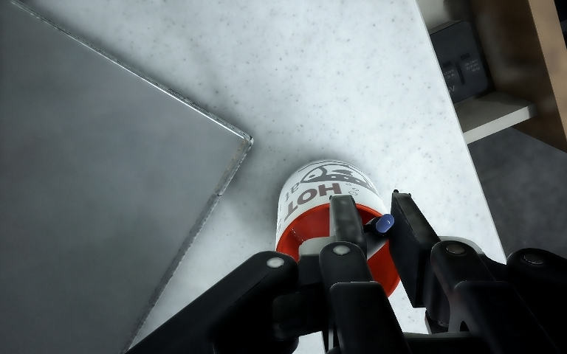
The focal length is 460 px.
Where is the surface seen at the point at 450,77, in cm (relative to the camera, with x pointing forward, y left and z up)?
(46.6, -16.9, 10.1)

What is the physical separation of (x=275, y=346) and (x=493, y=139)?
1.274m

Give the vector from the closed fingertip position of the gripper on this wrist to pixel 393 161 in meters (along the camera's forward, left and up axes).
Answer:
(0.199, -0.056, 0.029)

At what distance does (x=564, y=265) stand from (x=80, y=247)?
350 mm

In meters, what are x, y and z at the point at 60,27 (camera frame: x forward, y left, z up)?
(0.323, 0.157, 0.105)

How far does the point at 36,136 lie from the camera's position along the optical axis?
345 millimetres

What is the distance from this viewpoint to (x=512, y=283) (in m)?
0.118

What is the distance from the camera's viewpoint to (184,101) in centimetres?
33.6

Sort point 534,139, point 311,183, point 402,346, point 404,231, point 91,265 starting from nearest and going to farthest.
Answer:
point 402,346 < point 404,231 < point 311,183 < point 91,265 < point 534,139

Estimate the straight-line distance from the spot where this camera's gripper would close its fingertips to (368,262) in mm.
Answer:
181

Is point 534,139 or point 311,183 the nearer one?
point 311,183

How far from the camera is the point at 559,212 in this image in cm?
131.4

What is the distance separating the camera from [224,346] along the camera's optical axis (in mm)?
99

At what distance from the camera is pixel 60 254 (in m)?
0.375

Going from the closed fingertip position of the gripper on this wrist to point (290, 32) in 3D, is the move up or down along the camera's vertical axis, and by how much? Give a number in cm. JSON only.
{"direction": "up", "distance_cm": 12.3}

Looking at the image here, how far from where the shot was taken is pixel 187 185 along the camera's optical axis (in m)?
0.355

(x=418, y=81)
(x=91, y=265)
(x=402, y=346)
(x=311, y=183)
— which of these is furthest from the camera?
(x=91, y=265)

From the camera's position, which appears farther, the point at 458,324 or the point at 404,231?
the point at 404,231

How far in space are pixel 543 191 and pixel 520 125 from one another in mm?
949

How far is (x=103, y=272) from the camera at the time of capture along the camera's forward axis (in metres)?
0.380

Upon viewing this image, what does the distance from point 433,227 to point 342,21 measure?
184 mm

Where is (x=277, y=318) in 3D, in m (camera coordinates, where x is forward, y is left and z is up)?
(0.119, 0.001, -0.037)

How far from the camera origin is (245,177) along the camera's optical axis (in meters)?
0.376

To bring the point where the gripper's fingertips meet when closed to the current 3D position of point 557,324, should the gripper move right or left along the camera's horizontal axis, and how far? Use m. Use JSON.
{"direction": "right", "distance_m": 0.041}

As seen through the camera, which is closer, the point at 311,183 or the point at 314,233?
the point at 311,183

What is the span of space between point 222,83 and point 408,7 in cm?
14.8

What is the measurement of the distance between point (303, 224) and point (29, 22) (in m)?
0.249
